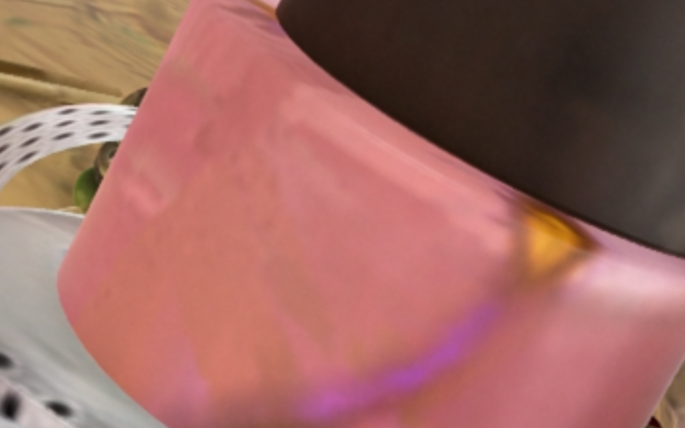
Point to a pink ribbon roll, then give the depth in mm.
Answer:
(462, 404), 199 mm

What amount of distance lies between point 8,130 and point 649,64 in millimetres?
99

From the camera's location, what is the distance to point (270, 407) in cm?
19.8

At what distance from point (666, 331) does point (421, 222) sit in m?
0.033

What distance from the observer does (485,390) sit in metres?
0.199

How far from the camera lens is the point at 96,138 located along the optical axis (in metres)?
0.239

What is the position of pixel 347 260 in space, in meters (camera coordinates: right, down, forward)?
(0.000, 0.005, 0.196)

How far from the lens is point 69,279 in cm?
21.8

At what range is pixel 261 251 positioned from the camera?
19.8 cm

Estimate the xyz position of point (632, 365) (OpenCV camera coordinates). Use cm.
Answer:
(3.1, 1.6, 20.8)

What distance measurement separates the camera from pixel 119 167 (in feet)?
0.714

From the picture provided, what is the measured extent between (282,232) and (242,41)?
0.022m

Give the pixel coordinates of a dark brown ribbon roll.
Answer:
(488,65)

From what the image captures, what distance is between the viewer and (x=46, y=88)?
41.9cm

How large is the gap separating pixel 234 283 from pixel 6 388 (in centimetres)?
2.5

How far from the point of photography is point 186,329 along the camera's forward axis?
7.93 inches
